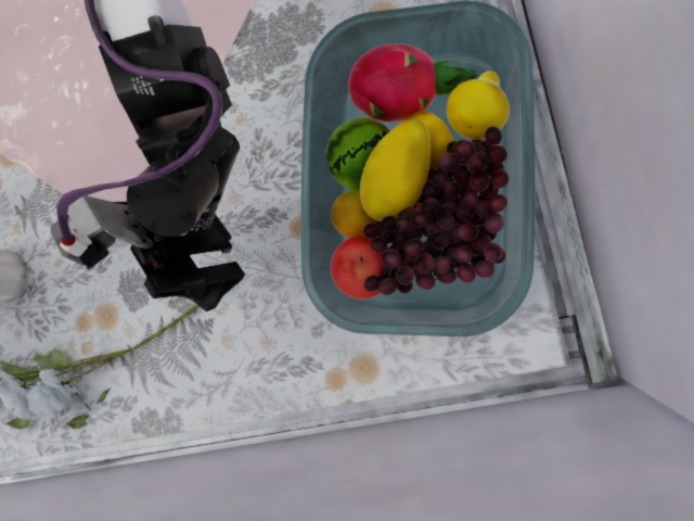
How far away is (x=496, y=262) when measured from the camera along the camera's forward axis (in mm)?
583

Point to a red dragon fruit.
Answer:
[375, 90]

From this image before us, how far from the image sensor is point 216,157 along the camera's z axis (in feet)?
1.549

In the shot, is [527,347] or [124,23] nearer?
[124,23]

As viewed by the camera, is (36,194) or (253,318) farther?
(36,194)

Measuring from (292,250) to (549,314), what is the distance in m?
0.331

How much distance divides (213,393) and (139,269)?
0.681 ft

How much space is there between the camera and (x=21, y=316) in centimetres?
84.0

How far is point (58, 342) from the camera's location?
0.818 m

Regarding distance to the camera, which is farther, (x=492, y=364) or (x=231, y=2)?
(x=231, y=2)

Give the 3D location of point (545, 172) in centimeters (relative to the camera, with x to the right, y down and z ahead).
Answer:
(25.1, -11.1, 68.5)

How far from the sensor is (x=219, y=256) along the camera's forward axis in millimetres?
755

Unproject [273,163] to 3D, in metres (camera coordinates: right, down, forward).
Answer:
(-0.099, -0.131, 0.742)

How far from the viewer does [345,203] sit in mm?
643

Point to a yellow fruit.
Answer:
(390,178)

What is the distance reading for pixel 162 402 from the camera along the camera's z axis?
0.764 meters

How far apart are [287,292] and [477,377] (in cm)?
26.4

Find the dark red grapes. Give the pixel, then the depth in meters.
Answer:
[448,226], 0.578 meters

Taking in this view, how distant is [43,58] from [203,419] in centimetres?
60.7

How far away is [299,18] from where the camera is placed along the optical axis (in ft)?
2.446
